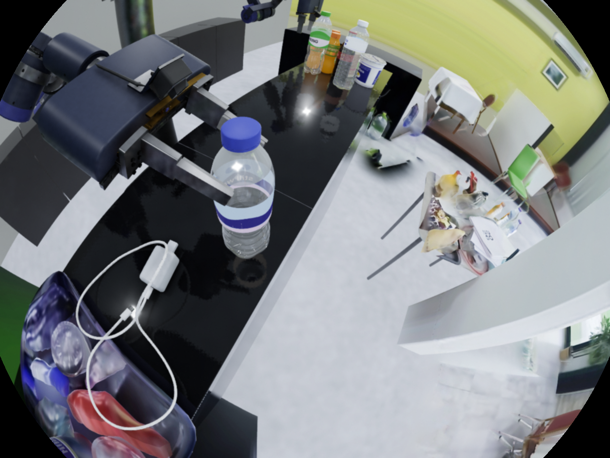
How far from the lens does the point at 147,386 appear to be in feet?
0.630

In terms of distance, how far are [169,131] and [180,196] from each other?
2.553 ft

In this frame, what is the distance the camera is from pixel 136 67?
12.1 centimetres

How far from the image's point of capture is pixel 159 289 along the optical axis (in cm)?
24.7

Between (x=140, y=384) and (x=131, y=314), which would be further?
(x=131, y=314)

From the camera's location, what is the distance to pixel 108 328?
0.704 feet

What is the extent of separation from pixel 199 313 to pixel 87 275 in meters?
0.210

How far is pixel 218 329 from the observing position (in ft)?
0.840

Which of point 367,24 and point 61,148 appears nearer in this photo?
point 61,148

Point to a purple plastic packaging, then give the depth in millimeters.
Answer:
[59,299], 189 millimeters

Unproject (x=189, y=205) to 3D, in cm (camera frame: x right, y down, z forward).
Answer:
(-18.6, -3.8, 33.3)

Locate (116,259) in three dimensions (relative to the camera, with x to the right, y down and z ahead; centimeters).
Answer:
(-28.5, 4.6, 26.0)

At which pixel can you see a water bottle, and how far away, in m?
[360, 37], 0.458 m

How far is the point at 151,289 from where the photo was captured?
24.6 cm

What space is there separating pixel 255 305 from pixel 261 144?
0.649ft

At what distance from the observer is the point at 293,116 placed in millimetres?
494

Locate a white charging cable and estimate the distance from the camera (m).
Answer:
[127,311], 0.229 m

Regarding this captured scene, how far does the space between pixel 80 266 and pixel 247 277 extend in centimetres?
29.4

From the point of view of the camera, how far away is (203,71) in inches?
6.65

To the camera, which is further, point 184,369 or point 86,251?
point 86,251
